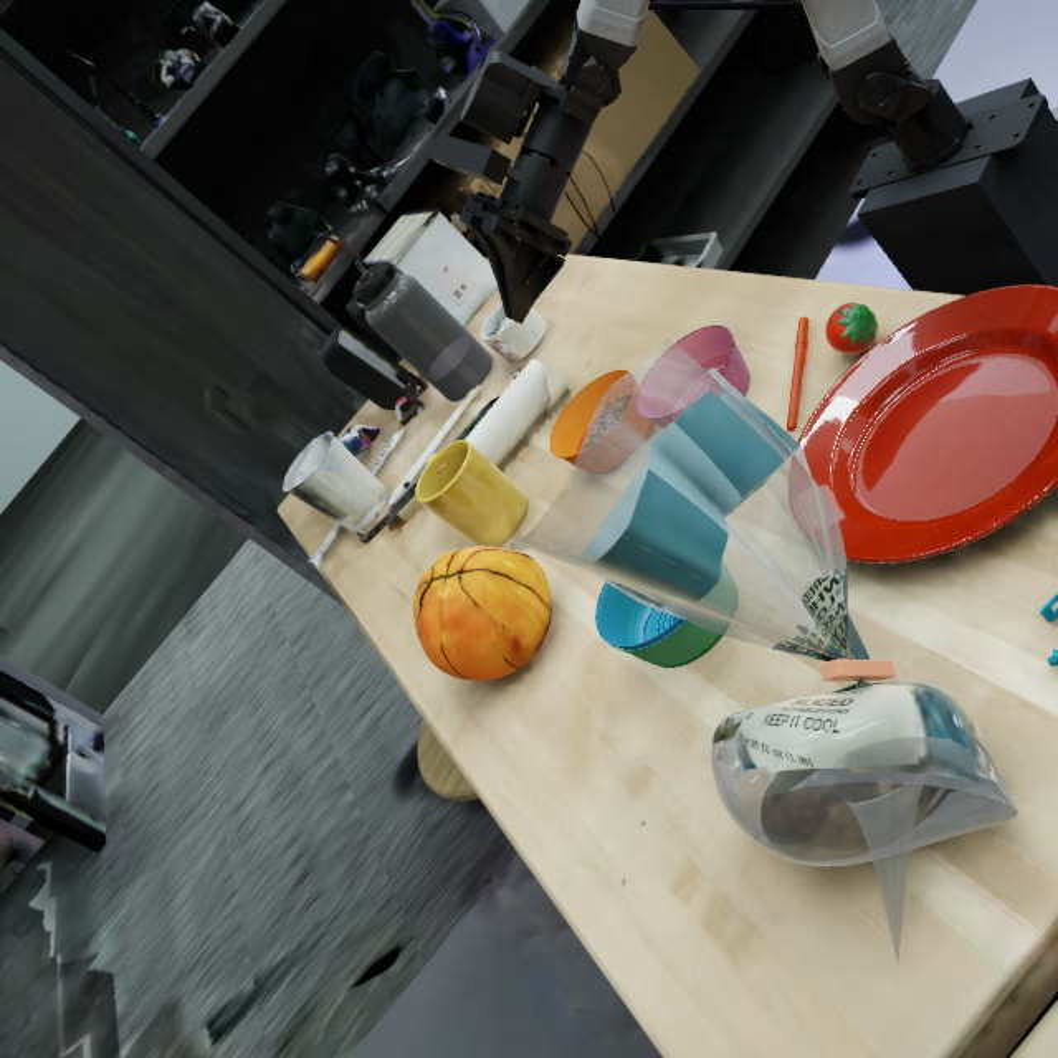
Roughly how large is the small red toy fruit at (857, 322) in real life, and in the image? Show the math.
Physical size: about 4.5 cm
Edge pixels: (833, 347), (871, 309)
Apparent size = sqrt((871 - 833)^2 + (347 - 309)^2) = 54 px
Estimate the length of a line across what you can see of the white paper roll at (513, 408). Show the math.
Physical size: about 5.3 cm
Edge pixels: (499, 396), (532, 424)
Apparent size = sqrt((532 - 499)^2 + (424 - 396)^2) = 43 px
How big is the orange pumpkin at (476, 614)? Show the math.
Physical size: about 13.3 cm
Edge pixels: (413, 614), (551, 614)
Apparent size = 551 - 413 = 138 px
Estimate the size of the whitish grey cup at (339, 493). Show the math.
Physical size: about 14.8 cm
Edge pixels: (299, 453), (370, 523)
Apparent size = sqrt((370 - 299)^2 + (523 - 453)^2) = 100 px
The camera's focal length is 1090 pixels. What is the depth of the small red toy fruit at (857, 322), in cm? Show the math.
Distance = focal length * physical size / apparent size = 1090 * 4.5 / 54 = 90.8 cm
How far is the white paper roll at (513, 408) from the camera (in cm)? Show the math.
Distance = focal length * physical size / apparent size = 1090 * 5.3 / 43 = 134.3 cm
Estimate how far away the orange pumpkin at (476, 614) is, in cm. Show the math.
Distance = focal length * physical size / apparent size = 1090 * 13.3 / 138 = 105.1 cm
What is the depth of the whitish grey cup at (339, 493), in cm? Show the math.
Distance = focal length * physical size / apparent size = 1090 * 14.8 / 100 = 161.3 cm
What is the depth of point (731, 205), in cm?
276.8
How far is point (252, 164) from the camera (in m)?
2.419
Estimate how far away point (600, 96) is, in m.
1.021
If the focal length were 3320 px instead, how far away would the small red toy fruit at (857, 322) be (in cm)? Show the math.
Distance = focal length * physical size / apparent size = 3320 * 4.5 / 54 = 276.7 cm
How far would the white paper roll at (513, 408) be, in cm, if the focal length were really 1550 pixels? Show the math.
Distance = focal length * physical size / apparent size = 1550 * 5.3 / 43 = 191.0 cm
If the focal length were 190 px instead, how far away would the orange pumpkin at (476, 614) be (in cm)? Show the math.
Distance = focal length * physical size / apparent size = 190 * 13.3 / 138 = 18.3 cm
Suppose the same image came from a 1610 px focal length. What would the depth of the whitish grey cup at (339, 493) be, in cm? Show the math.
Distance = focal length * physical size / apparent size = 1610 * 14.8 / 100 = 238.3 cm
